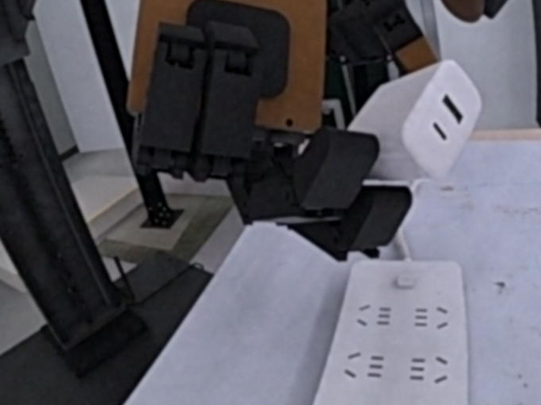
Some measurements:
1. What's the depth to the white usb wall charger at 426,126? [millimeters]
133 millimeters
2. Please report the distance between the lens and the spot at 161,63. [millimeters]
170 millimeters
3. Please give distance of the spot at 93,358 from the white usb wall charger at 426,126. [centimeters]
66.3 centimeters
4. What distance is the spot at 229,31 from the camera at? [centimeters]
19.1 centimeters
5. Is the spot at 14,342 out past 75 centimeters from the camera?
Yes
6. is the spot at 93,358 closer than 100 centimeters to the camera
Yes
